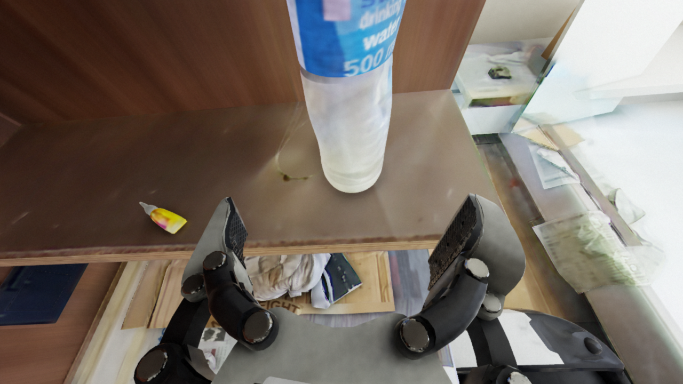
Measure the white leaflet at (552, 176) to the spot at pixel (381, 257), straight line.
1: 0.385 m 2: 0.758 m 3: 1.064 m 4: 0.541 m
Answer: 3
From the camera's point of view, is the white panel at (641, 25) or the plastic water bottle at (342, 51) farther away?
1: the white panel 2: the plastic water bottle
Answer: 1
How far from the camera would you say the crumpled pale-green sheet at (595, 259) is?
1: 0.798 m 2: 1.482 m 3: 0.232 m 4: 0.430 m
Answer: 1
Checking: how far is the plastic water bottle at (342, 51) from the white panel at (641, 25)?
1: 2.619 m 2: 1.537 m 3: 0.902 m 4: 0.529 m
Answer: 2
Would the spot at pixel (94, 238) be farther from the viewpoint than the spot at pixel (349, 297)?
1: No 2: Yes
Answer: 1
